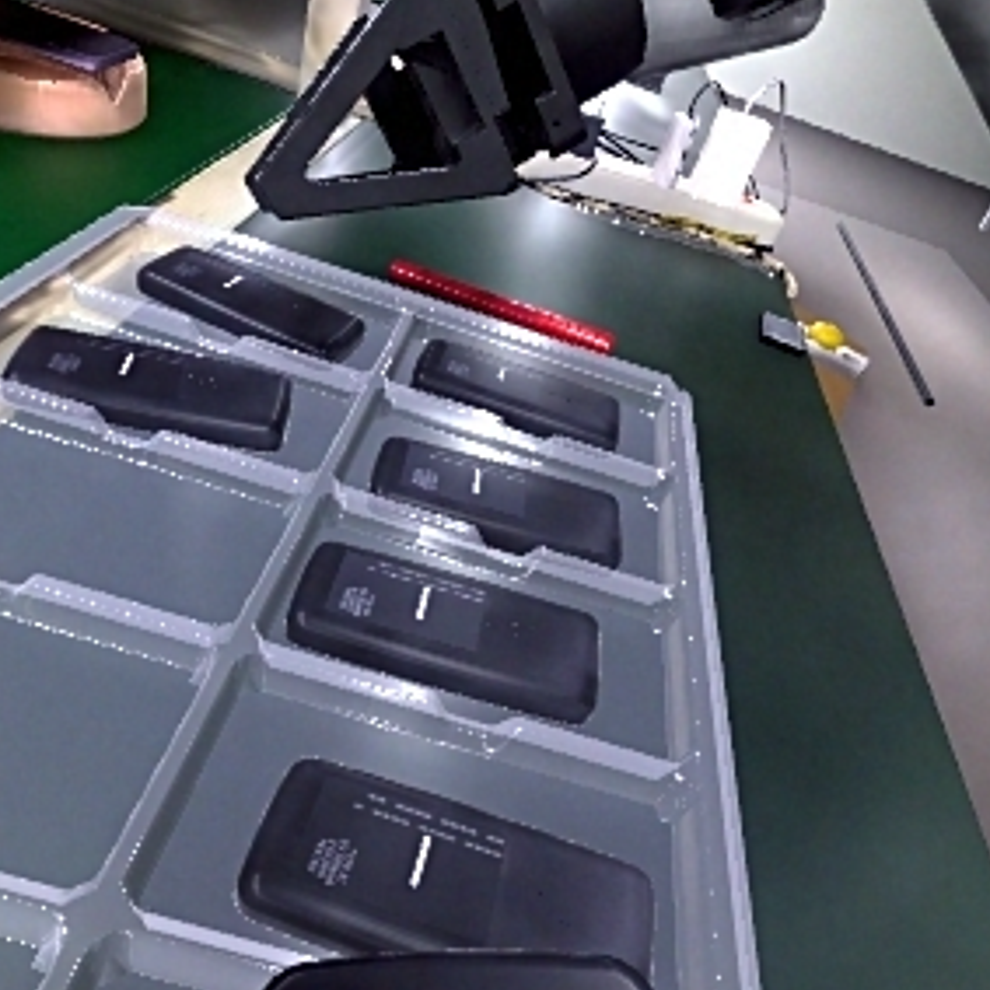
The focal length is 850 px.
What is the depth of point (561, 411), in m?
0.42
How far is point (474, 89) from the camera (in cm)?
25.9
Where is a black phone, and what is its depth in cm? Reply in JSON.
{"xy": [501, 652], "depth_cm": 28.6}
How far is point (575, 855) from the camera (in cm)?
23.5
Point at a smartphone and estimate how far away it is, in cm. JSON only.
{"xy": [19, 26], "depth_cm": 52.1}
